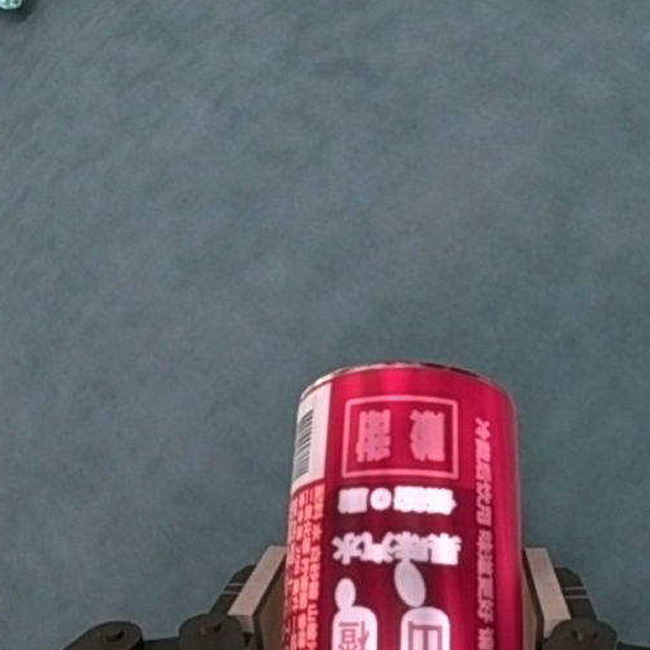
**From where this photo was taken, how far away is point column 346, row 414 (inches)? Leave out the unit.**
5.4

**Find the real distance, not the image one, between point column 499, row 603 and point column 329, row 602. I need it in inches. Leave out the unit.**
1.3

**what depth is point column 445, row 517 at
I need it in inches. Leave out the unit.**
4.7

**What's the depth of point column 380, row 505 in this frame (inches)? Leave out the unit.**
4.8

**How much distance lies between point column 380, row 505 and point column 346, row 414, point to point (inches)? Leave out the unit.**
0.9

**Checking: how far is point column 329, row 602 from my camera right now (inches)? Leave out the unit.**
4.6

